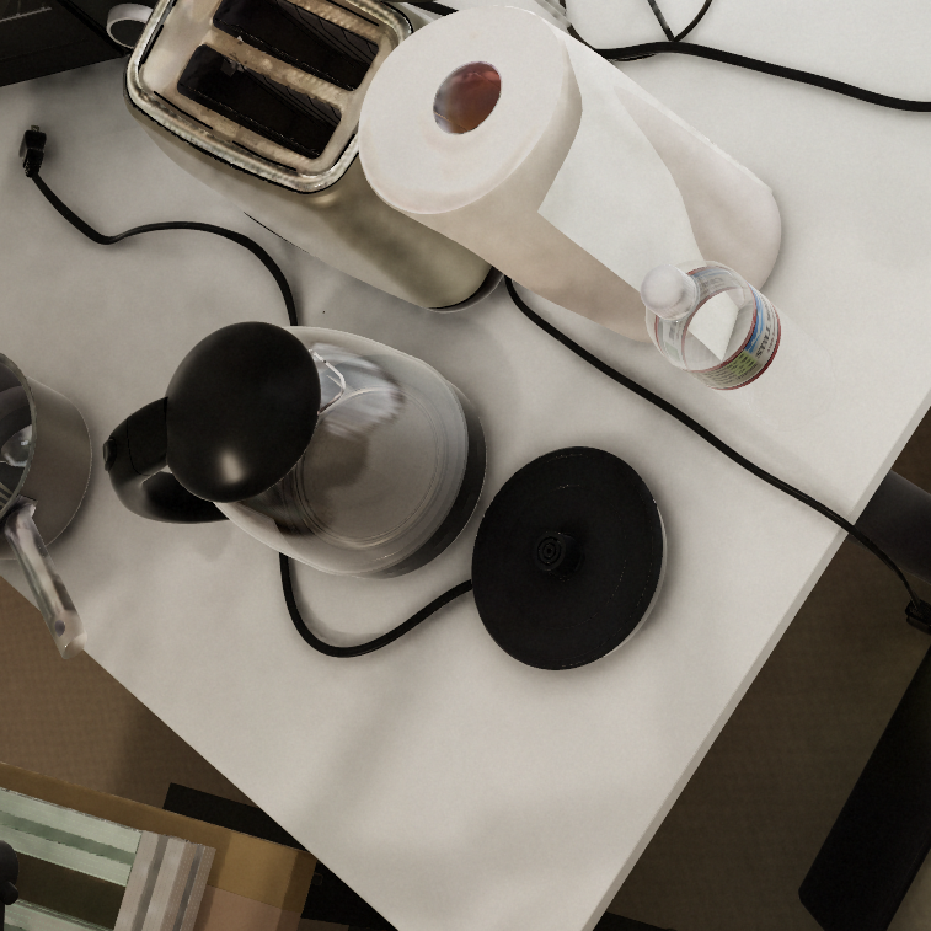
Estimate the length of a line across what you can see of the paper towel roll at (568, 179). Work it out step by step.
Physical span ≈ 13.6 cm
Edges: (510, 277), (629, 78)
Span in pixels = √((629 − 510)² + (277 − 78)²) = 232 px
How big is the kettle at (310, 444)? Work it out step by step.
Physical span ≈ 22.6 cm
Edges: (159, 399), (480, 495)
Span in pixels = √((480 − 159)² + (495 − 399)²) = 335 px
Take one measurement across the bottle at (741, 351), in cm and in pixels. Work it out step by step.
Physical span ≈ 6.2 cm
Edges: (714, 390), (774, 305)
Span in pixels = √((774 − 714)² + (390 − 305)²) = 104 px
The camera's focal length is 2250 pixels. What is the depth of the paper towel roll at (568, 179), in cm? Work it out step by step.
Distance from the camera = focal length × physical span ÷ span in pixels = 2250 × 13.6 ÷ 232 = 131.9 cm
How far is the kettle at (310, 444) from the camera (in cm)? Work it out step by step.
Distance from the camera = focal length × physical span ÷ span in pixels = 2250 × 22.6 ÷ 335 = 151.8 cm
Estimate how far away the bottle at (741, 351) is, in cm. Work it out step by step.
Distance from the camera = focal length × physical span ÷ span in pixels = 2250 × 6.2 ÷ 104 = 134.1 cm
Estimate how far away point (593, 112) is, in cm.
122.4
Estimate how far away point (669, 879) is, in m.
2.191
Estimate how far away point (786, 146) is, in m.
1.468
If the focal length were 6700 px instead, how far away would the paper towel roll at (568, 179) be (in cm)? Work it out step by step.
Distance from the camera = focal length × physical span ÷ span in pixels = 6700 × 13.6 ÷ 232 = 392.8 cm
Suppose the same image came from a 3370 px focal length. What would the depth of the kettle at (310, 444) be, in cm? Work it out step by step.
Distance from the camera = focal length × physical span ÷ span in pixels = 3370 × 22.6 ÷ 335 = 227.3 cm
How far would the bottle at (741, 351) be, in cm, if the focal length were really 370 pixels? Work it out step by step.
Distance from the camera = focal length × physical span ÷ span in pixels = 370 × 6.2 ÷ 104 = 22.1 cm
